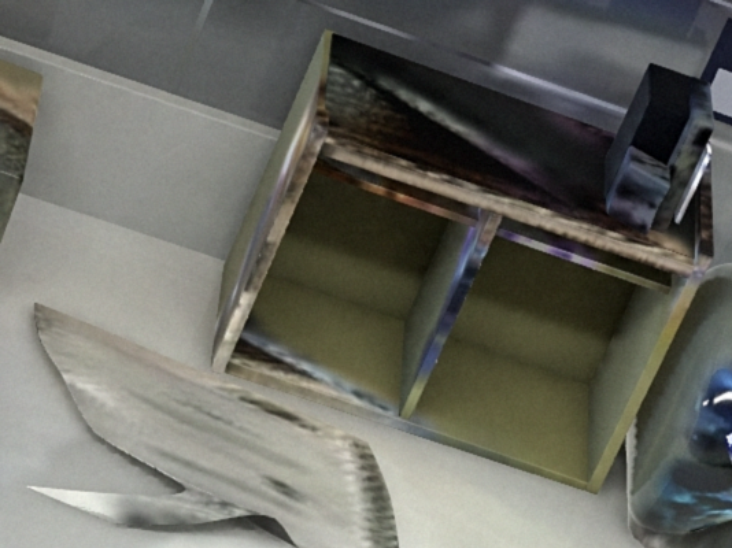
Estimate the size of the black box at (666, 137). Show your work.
Real size ~ 11.1 cm
Edge pixels: (626, 224), (695, 76)
Apparent size = sqrt((695 - 626)**2 + (224 - 76)**2) = 163 px
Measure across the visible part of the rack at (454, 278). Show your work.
Real size ~ 29.5 cm
Edge pixels: (253, 195), (674, 334)
Apparent size = sqrt((674 - 253)**2 + (334 - 195)**2) = 443 px
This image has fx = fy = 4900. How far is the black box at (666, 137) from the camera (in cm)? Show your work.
Distance = focal length * real size / apparent size = 4900 * 11.1 / 163 = 333.7 cm
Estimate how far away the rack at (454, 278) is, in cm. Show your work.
Distance = focal length * real size / apparent size = 4900 * 29.5 / 443 = 326.3 cm
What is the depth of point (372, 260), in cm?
335.2
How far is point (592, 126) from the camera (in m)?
3.29
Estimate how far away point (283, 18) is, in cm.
327.4
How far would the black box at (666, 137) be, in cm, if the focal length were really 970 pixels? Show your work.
Distance = focal length * real size / apparent size = 970 * 11.1 / 163 = 66.1 cm
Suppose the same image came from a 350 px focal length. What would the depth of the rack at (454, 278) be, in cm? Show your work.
Distance = focal length * real size / apparent size = 350 * 29.5 / 443 = 23.3 cm
